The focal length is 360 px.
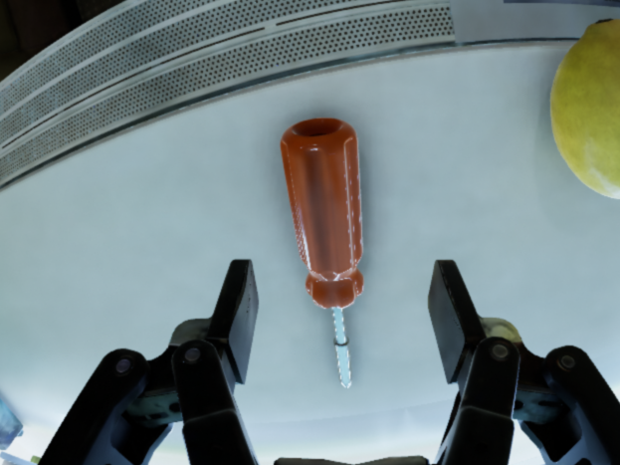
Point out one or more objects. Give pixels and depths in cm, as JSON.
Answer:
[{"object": "red screwdriver", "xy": [326, 170], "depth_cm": 12.7}]

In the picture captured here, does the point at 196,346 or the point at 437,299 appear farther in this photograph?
the point at 437,299

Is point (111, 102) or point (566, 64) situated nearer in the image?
point (566, 64)

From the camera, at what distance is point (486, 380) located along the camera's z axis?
0.231 ft

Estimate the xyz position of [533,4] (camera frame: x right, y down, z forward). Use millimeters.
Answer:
(196, -207, 238)

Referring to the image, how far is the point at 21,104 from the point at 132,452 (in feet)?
1.38

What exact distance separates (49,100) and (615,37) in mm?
461

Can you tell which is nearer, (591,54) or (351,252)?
(591,54)

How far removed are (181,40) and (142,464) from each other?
0.32 metres

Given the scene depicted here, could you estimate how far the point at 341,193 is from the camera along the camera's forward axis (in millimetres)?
134

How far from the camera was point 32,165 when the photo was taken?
35.2 cm

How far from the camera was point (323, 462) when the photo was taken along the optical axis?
0.06 metres

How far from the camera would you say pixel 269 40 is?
0.28 metres

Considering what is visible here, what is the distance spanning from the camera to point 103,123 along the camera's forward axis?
32.6cm

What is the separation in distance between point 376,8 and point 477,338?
0.28m

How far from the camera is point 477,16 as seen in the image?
253mm

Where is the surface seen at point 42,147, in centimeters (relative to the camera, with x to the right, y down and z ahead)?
(-31.6, -9.9, 34.1)

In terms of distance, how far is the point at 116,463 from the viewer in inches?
2.64
